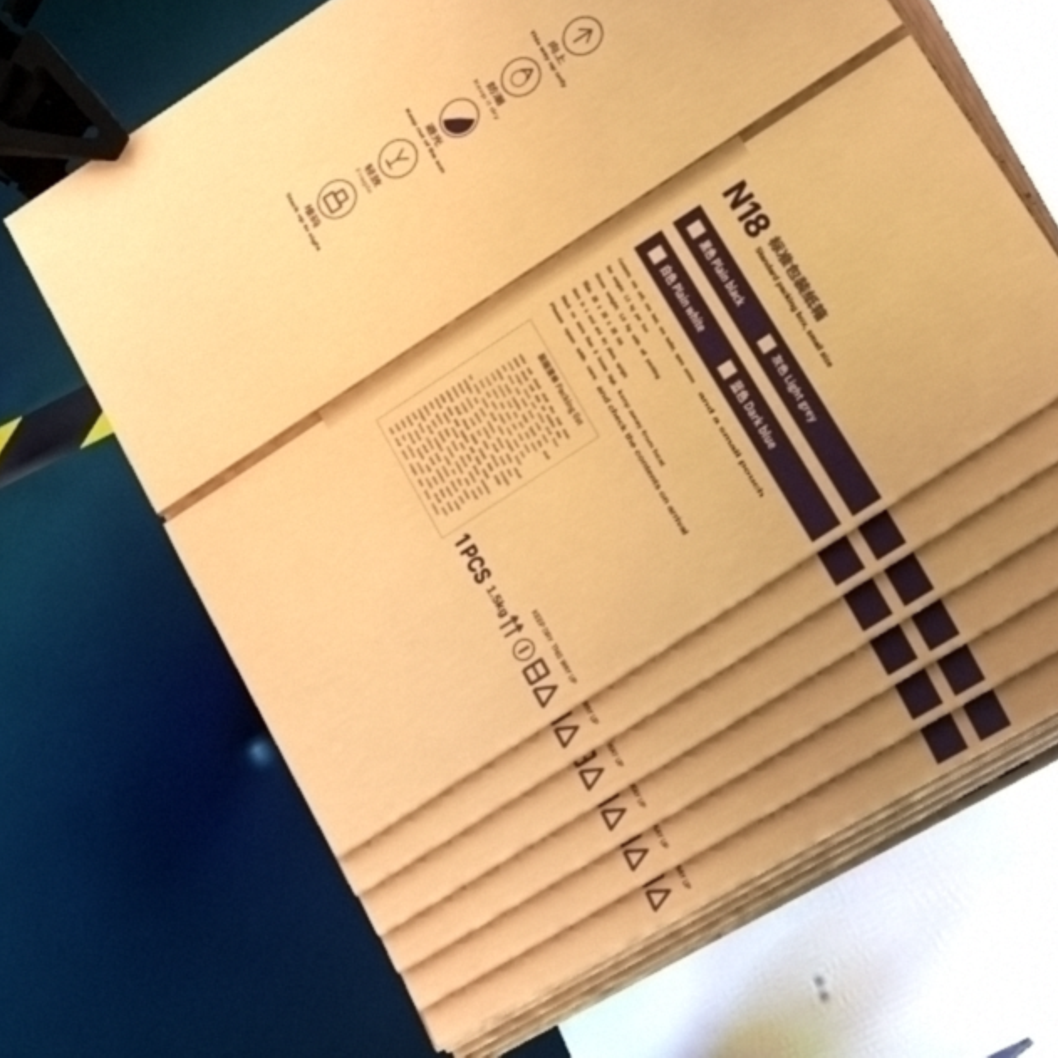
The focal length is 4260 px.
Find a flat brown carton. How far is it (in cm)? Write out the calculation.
Pixel: (512, 539)
Endpoints: (166, 531), (920, 49)
Size in the image = sqrt((920 - 166)^2 + (531 - 49)^2) = 895 px
Actual size: about 44.0 cm
Distance from the camera = focal length * actual size / size in the image = 4260 * 44.0 / 895 = 209.4 cm
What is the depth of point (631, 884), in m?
1.996
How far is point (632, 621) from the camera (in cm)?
201.3
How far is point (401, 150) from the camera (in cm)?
213.8
